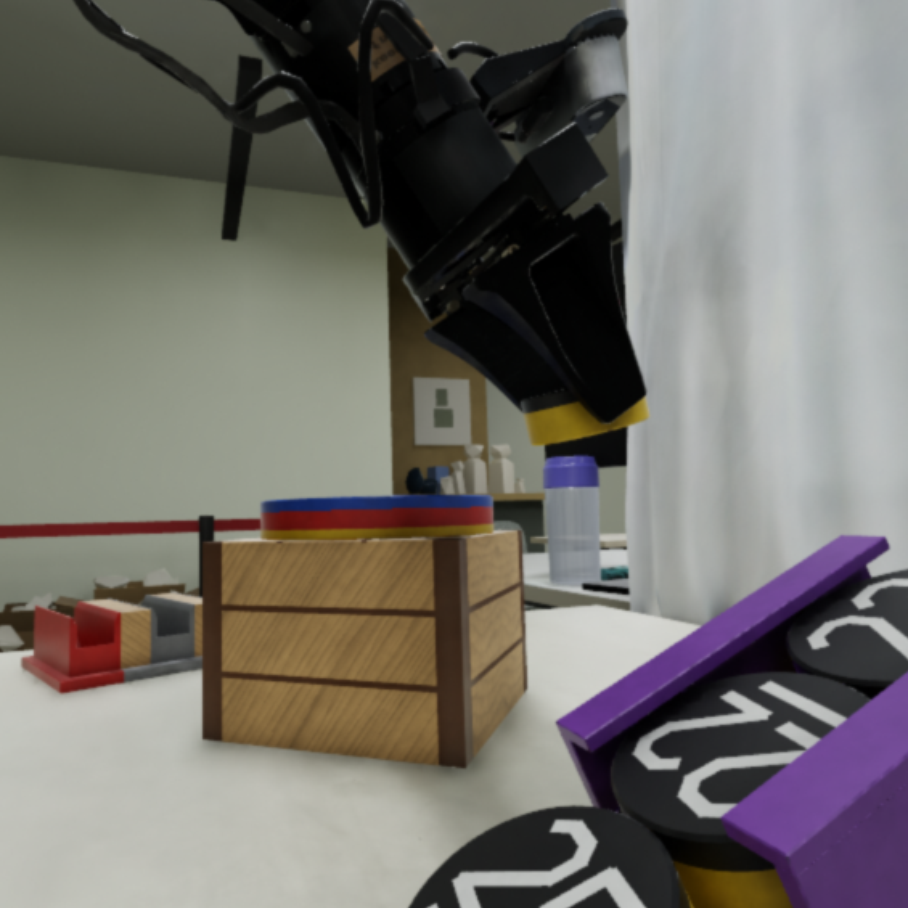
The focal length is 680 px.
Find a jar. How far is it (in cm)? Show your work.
Location: (580, 550)
Opposite edges: (571, 488), (574, 584)
Span in the image = √((574 − 571)² + (584 − 488)²) = 96 px
Real span ≈ 13.8 cm
Distance from the camera = focal length × real span ÷ span in the image = 680 × 13.8 ÷ 96 = 97.8 cm
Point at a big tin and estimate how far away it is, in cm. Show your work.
Location: (336, 521)
Opposite edges: (260, 520), (493, 514)
Span in the image = √((493 − 260)² + (520 − 514)²) = 233 px
Real span ≈ 11.9 cm
Distance from the camera = focal length × real span ÷ span in the image = 680 × 11.9 ÷ 233 = 34.7 cm
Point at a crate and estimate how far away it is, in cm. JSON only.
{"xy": [442, 672], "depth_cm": 29.0}
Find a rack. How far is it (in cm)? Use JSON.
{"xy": [137, 645], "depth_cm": 46.6}
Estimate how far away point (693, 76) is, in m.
0.630
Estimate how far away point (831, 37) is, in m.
0.501
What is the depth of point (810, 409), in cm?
51.3
